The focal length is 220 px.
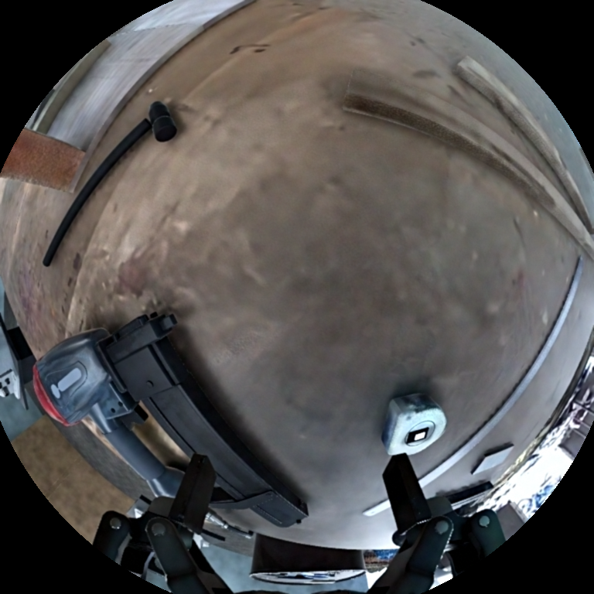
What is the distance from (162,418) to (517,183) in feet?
1.518

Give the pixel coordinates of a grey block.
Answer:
(489,458)

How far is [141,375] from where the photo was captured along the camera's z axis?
0.145 metres

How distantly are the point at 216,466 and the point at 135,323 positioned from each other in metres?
0.159

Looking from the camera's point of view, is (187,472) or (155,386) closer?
(187,472)

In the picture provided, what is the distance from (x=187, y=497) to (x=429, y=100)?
0.314m

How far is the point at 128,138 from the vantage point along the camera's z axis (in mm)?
132

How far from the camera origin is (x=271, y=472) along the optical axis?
0.646 feet

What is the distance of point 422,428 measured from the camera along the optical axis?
162 millimetres

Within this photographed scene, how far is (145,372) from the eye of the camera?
0.145 m

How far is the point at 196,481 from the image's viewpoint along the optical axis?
2.45 inches

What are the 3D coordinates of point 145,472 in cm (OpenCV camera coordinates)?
(-18.0, 20.8, 15.8)

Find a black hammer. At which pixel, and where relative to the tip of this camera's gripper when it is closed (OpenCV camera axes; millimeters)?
(162, 121), offset (-120, -234, 33)

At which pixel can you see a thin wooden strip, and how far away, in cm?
(425, 107), 12.2 cm

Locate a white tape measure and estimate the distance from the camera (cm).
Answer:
(406, 427), 16.1 cm

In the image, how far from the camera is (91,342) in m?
0.136

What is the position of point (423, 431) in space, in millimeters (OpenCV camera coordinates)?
(121, 128, 160)

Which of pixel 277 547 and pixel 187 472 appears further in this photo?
pixel 277 547

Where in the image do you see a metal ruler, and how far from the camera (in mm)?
[481,435], 201 mm

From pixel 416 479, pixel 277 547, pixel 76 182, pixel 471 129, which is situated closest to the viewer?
pixel 416 479

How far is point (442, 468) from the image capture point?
0.208m

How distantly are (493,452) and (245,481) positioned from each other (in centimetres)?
41.2
